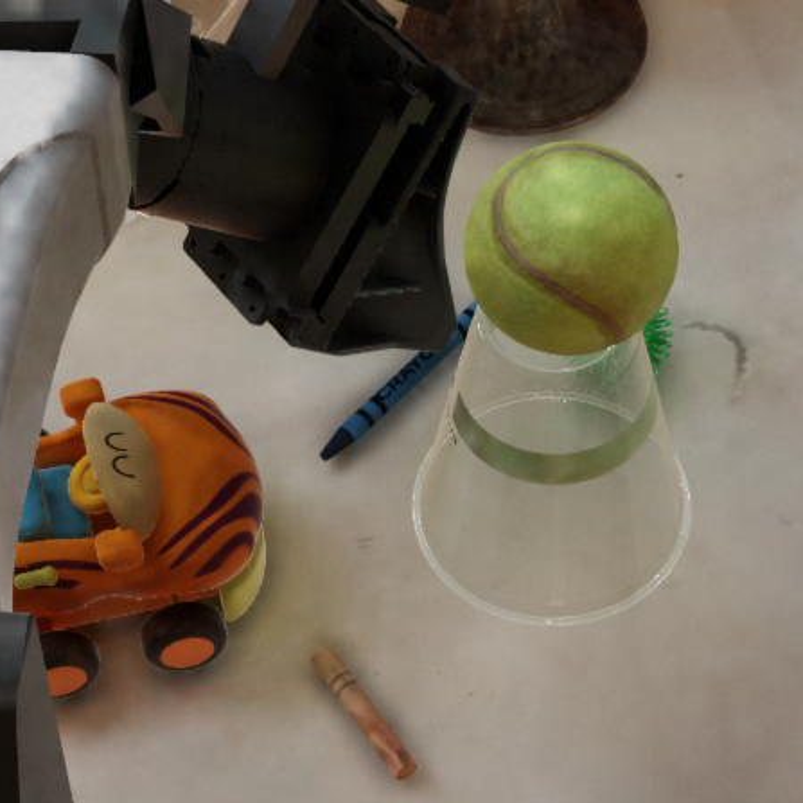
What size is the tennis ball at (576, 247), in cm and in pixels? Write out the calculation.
Actual size: about 6.4 cm
Edges: (463, 247), (679, 247)
Size in pixels = 679 - 463 = 216 px
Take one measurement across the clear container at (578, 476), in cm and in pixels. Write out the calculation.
Actual size: about 9.2 cm
Edges: (427, 453), (689, 493)
Size in pixels = sqrt((689 - 427)^2 + (493 - 453)^2) = 265 px
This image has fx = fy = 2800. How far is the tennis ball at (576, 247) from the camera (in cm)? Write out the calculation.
Distance from the camera = focal length * actual size / size in pixels = 2800 * 6.4 / 216 = 83.0 cm
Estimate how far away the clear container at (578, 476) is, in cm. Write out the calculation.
Distance from the camera = focal length * actual size / size in pixels = 2800 * 9.2 / 265 = 97.2 cm
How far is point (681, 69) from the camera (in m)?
1.06
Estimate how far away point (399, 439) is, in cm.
98.3
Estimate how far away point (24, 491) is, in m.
0.70
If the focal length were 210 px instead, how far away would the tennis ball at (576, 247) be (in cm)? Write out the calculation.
Distance from the camera = focal length * actual size / size in pixels = 210 * 6.4 / 216 = 6.2 cm
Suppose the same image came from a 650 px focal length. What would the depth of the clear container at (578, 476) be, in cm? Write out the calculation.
Distance from the camera = focal length * actual size / size in pixels = 650 * 9.2 / 265 = 22.6 cm
